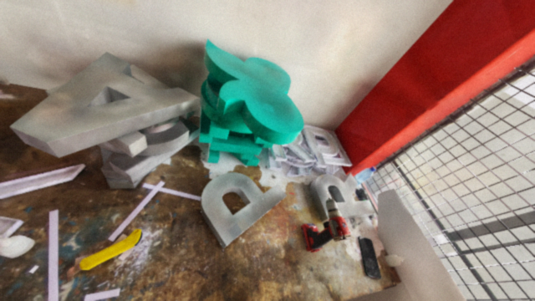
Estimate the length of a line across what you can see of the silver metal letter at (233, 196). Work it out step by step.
Actual span ≈ 23.9 cm
Edges: (217, 176), (255, 222)
Span in the image = √((255 - 217)² + (222 - 176)²) = 60 px
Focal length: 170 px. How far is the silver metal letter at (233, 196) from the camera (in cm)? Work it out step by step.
Depth = focal length · actual span / span in the image = 170 · 23.9 / 60 = 67.7 cm
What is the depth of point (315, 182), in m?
0.901
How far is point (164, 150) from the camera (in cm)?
56.9
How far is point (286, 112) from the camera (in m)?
0.563
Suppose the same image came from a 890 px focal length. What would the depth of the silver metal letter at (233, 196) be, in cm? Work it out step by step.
Depth = focal length · actual span / span in the image = 890 · 23.9 / 60 = 354.5 cm
